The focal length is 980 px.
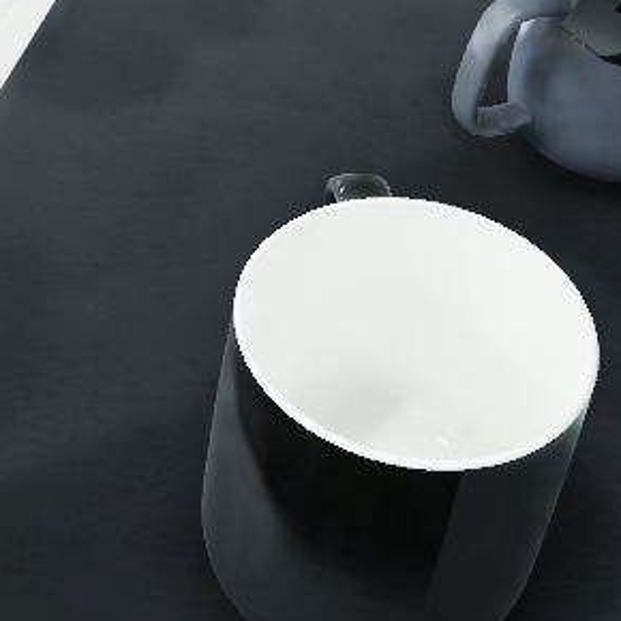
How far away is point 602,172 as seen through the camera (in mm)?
390

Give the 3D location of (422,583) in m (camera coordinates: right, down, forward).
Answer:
(0.025, 0.061, 0.216)

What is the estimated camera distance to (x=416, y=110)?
0.428 meters

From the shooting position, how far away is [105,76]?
425 millimetres

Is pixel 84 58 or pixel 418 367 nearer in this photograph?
pixel 418 367

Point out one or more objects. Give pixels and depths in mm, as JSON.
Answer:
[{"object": "black cup", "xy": [395, 416], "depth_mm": 301}]

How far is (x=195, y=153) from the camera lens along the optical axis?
395 mm

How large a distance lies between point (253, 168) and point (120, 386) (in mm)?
120

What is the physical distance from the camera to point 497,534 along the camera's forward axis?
0.692 ft

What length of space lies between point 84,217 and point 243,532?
17.1 cm

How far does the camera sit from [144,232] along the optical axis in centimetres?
36.0

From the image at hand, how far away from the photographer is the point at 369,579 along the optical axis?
215 millimetres

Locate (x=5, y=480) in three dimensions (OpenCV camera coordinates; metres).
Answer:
(-0.088, 0.049, 0.283)

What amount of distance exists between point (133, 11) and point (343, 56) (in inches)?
3.93

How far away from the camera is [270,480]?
0.692 feet

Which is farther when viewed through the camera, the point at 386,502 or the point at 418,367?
the point at 418,367

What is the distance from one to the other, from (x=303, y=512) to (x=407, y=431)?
3.78 inches

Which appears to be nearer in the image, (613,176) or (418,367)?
(418,367)
